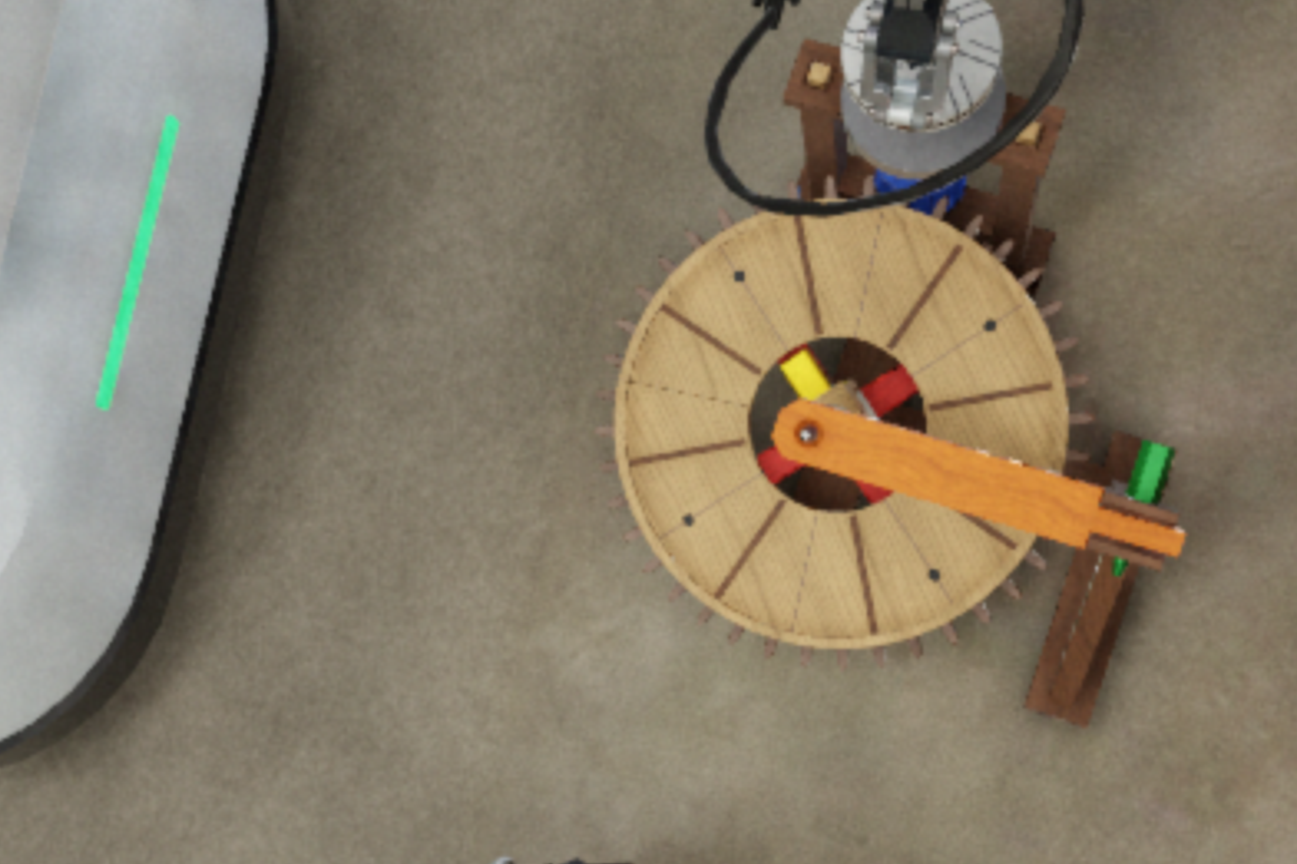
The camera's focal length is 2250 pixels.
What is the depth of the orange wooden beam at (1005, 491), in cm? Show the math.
Real span ≈ 19.9 cm
Opposite edges: (776, 423), (1180, 543)
Span in pixels = √((1180 - 776)² + (543 - 423)²) = 421 px
Distance from the camera = focal length · real span / span in pixels = 2250 · 19.9 / 421 = 106.4 cm
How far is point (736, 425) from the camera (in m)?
1.24
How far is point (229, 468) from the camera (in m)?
1.39
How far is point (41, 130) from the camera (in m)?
1.15
